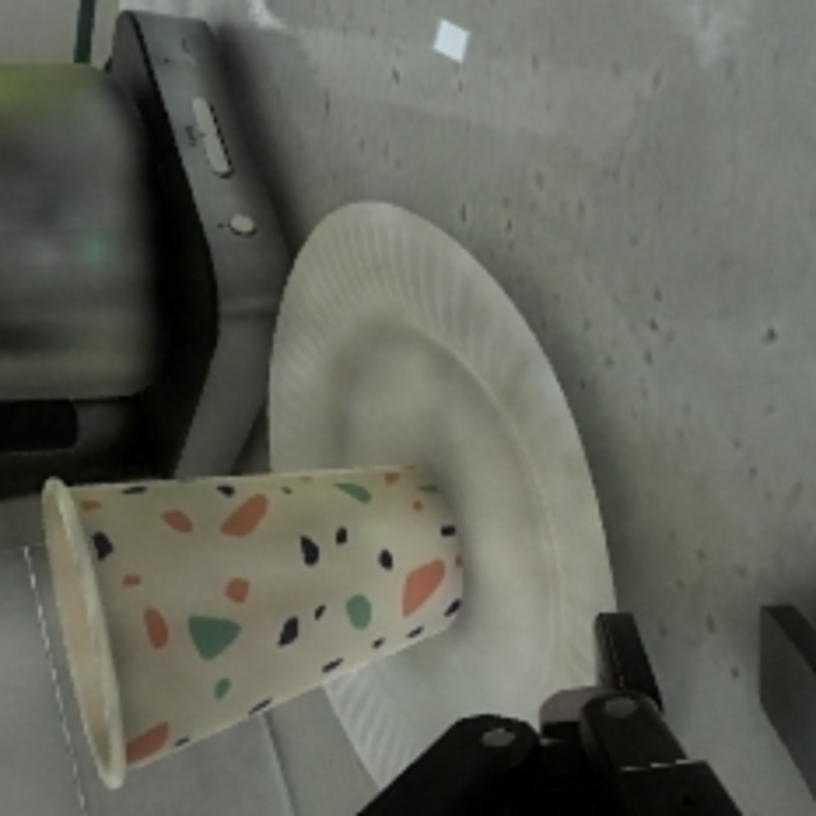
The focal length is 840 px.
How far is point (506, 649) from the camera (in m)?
0.261
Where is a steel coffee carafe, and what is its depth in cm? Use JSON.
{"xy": [40, 187], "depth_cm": 32.9}
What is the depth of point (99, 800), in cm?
45.6
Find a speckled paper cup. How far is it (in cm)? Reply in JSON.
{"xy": [187, 642], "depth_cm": 21.6}
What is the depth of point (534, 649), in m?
0.250
